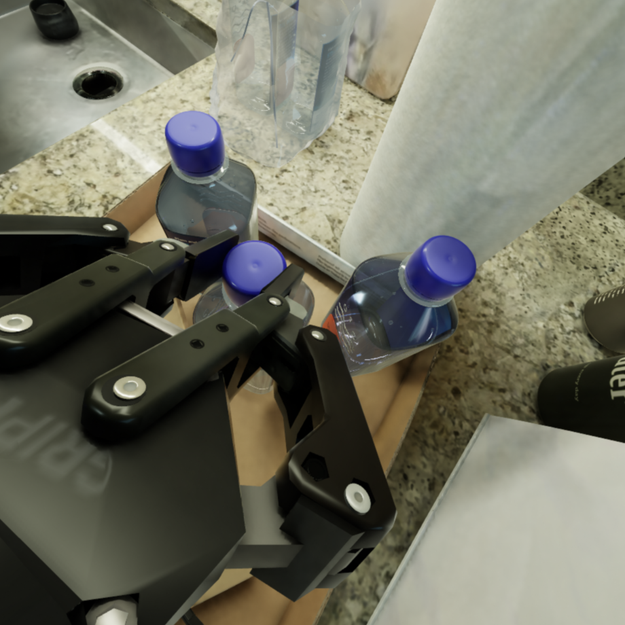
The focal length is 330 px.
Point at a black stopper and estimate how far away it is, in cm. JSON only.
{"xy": [65, 26], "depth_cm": 63.2}
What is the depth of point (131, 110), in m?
0.41
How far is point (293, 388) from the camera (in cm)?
10.6
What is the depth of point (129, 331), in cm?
8.0
